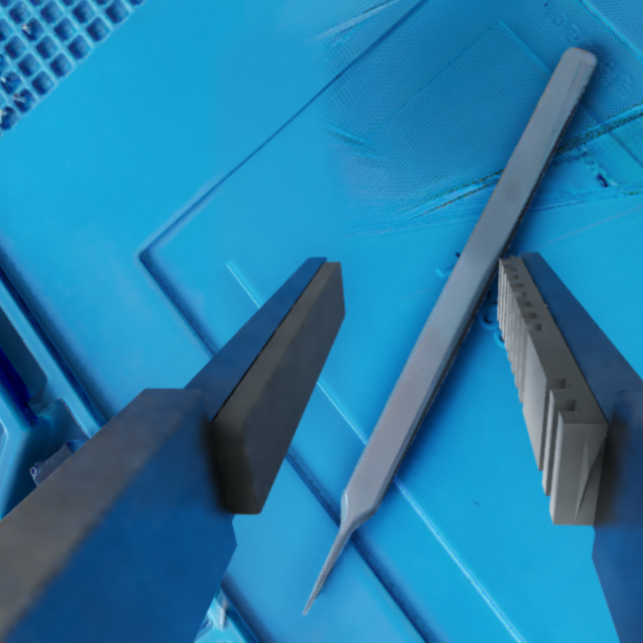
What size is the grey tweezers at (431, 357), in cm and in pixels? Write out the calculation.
Actual size: about 15.6 cm
Edges: (303, 614), (585, 50)
Size in the image = sqrt((585 - 303)^2 + (614 - 50)^2) = 631 px
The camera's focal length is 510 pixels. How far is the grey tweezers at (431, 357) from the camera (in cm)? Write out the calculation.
Distance from the camera = focal length * actual size / size in the image = 510 * 15.6 / 631 = 12.6 cm
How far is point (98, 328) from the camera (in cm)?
14.7
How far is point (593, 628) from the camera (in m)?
0.122
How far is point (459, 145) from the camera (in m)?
0.135
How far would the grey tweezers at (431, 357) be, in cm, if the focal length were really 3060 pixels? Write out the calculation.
Distance from the camera = focal length * actual size / size in the image = 3060 * 15.6 / 631 = 75.7 cm
